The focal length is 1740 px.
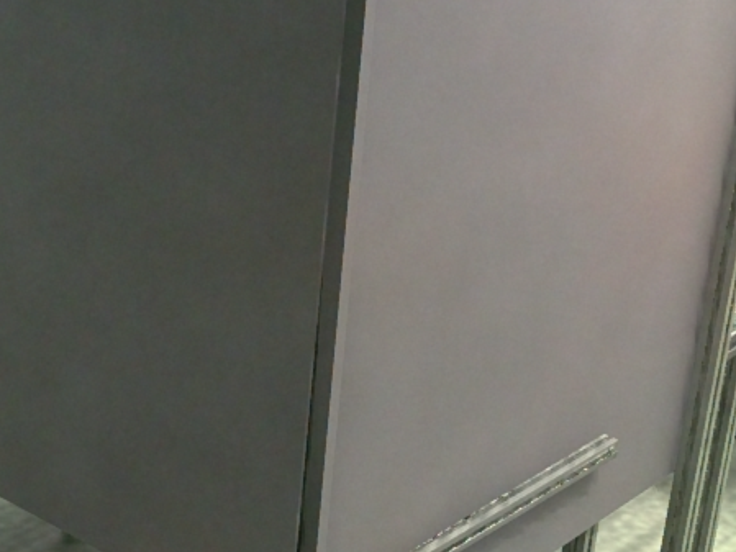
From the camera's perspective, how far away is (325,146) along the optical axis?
1.913 m

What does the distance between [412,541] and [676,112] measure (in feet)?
2.465

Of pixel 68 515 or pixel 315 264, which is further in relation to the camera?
pixel 68 515

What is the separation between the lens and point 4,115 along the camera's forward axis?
2224 millimetres

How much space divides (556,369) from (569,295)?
11.5 cm

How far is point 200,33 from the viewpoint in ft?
6.505

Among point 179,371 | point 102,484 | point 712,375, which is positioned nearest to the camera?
point 179,371

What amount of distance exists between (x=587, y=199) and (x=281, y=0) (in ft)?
2.281

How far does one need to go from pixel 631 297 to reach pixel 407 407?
22.24 inches

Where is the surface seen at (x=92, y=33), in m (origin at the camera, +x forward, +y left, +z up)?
(2.089, 0.331, 0.292)

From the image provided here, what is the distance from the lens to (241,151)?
1.990 metres

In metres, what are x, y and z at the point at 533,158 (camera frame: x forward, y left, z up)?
(2.279, -0.216, 0.154)

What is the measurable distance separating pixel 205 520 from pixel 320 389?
10.90 inches

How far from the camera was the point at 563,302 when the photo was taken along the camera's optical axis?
247.1 centimetres

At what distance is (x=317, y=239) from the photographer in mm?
1954

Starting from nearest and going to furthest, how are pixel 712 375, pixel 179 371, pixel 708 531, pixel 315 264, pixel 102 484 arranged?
pixel 315 264, pixel 179 371, pixel 102 484, pixel 712 375, pixel 708 531

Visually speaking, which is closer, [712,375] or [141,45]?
[141,45]

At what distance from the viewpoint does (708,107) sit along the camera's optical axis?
8.699 ft

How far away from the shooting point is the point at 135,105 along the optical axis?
81.73 inches

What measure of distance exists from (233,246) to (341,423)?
0.849 ft

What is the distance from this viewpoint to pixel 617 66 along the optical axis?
7.817 ft

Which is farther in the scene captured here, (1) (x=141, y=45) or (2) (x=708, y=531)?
(2) (x=708, y=531)

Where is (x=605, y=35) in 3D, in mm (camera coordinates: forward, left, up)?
(2331, -317, 321)
